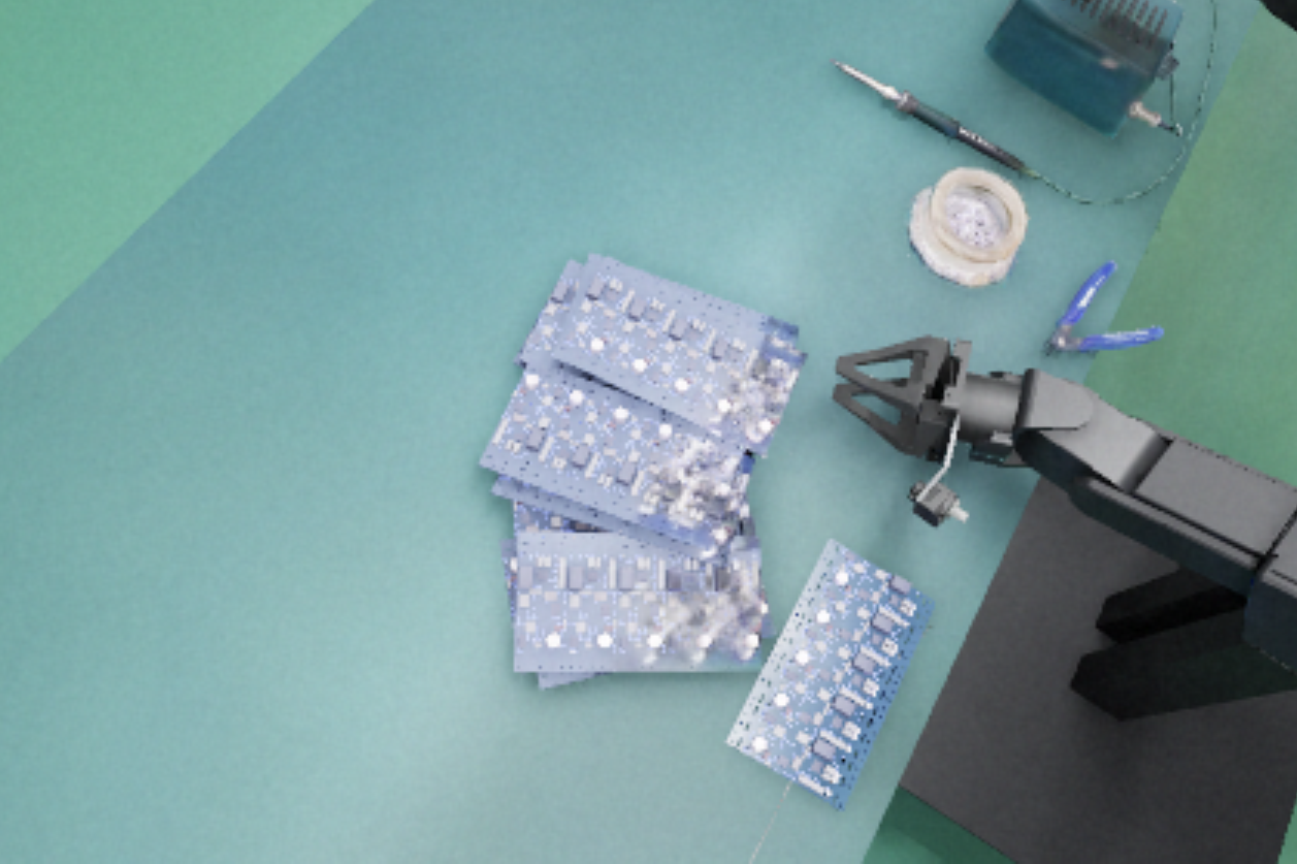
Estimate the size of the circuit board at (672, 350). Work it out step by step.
Physical size ≈ 18.8 cm
Edges: (579, 305), (786, 406)
Size in the image = sqrt((786 - 579)^2 + (406 - 305)^2) = 230 px
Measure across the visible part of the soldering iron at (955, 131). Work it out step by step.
Physical size ≈ 23.4 cm
Edges: (834, 59), (1035, 179)
Size in the image = sqrt((1035 - 834)^2 + (179 - 59)^2) = 234 px
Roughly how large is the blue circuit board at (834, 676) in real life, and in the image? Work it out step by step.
Physical size ≈ 18.6 cm
Edges: (784, 776), (888, 573)
Size in the image = sqrt((888 - 784)^2 + (776 - 573)^2) = 228 px
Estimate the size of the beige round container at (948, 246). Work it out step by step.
Physical size ≈ 9.7 cm
Edges: (928, 196), (1021, 243)
Size in the image = sqrt((1021 - 928)^2 + (243 - 196)^2) = 104 px
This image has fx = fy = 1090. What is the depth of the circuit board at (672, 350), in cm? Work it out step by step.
Depth = focal length * physical size / size in the image = 1090 * 18.8 / 230 = 89.1 cm
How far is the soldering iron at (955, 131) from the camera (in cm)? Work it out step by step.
Depth = focal length * physical size / size in the image = 1090 * 23.4 / 234 = 109.0 cm
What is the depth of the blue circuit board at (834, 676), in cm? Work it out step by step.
Depth = focal length * physical size / size in the image = 1090 * 18.6 / 228 = 88.9 cm
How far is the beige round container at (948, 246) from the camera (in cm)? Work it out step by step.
Depth = focal length * physical size / size in the image = 1090 * 9.7 / 104 = 101.7 cm
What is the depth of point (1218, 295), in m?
2.056
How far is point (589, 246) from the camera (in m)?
0.959
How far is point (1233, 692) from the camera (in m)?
1.207
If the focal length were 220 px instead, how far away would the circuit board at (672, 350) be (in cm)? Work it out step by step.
Depth = focal length * physical size / size in the image = 220 * 18.8 / 230 = 18.0 cm
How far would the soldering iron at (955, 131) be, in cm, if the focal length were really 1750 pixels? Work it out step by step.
Depth = focal length * physical size / size in the image = 1750 * 23.4 / 234 = 175.0 cm
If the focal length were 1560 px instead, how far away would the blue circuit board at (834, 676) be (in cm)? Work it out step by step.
Depth = focal length * physical size / size in the image = 1560 * 18.6 / 228 = 127.3 cm
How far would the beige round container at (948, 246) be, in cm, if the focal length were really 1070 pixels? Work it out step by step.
Depth = focal length * physical size / size in the image = 1070 * 9.7 / 104 = 99.8 cm
